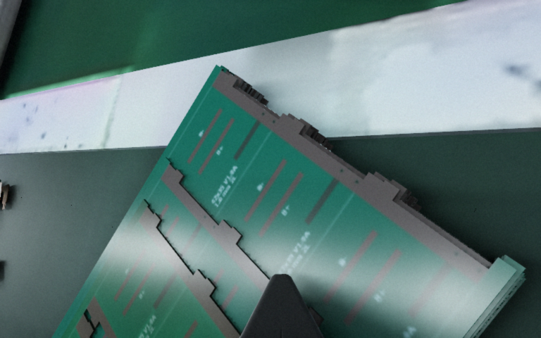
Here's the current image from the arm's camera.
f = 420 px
Point (201, 36) lies at roughly 211 millimetres from the camera.
Measured point to point, point (201, 36) and point (510, 20) are 140 millimetres apart.
The estimated distance from point (46, 84) to point (307, 327) is 293 millimetres.
In the real scene, point (207, 92) and point (248, 191) are separated by 45 millimetres, point to point.
The distance from the camera to point (307, 327) is 78 millimetres.
Point (248, 191) is at a depth of 132 millimetres.
